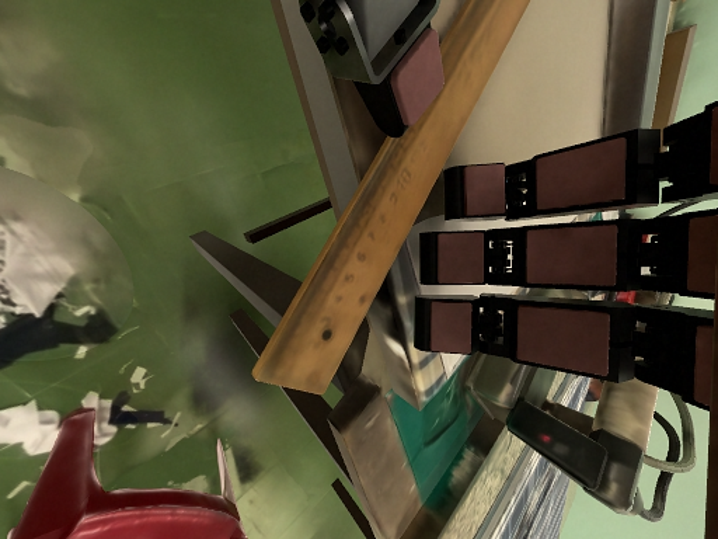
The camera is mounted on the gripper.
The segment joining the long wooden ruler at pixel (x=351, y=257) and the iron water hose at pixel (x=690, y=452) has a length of 409mm.
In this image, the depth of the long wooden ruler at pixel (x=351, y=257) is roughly 109mm.
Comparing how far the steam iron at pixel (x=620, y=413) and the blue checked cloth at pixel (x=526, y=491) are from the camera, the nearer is the steam iron.
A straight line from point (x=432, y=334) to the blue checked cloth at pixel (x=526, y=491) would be 543mm long.
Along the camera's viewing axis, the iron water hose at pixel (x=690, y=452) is 262mm out.
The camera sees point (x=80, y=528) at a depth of 502mm.
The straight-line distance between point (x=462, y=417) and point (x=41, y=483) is 863mm.
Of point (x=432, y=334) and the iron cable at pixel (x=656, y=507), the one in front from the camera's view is point (x=432, y=334).
